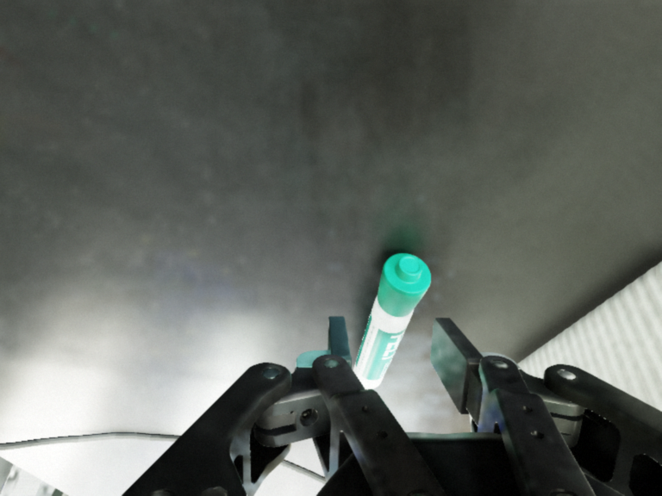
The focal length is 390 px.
* **point [254, 330] → the green marker at [374, 339] length (millimetres):** 70
* **point [525, 279] depth (millimetres):** 170
* **nearest pick (the green marker at [374, 339], point [47, 201]):** point [47, 201]
* **z offset point [254, 330] from point [487, 195] (millimetres):** 84
